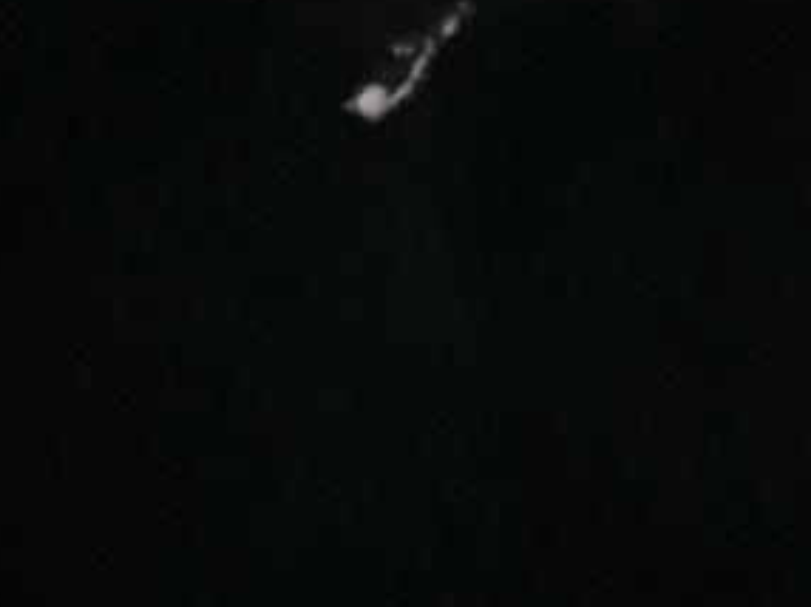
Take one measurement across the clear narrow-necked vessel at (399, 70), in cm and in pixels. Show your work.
Real size ~ 10.2 cm
Opposite edges: (354, 115), (467, 3)
Apparent size = sqrt((467 - 354)**2 + (115 - 3)**2) = 159 px
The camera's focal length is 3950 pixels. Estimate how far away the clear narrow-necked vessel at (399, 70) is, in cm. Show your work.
Distance from the camera = focal length * real size / apparent size = 3950 * 10.2 / 159 = 253.4 cm
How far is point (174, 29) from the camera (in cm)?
254.6
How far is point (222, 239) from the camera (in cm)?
247.0
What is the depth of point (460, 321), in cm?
243.8
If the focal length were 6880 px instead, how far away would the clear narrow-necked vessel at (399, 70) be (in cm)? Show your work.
Distance from the camera = focal length * real size / apparent size = 6880 * 10.2 / 159 = 441.4 cm
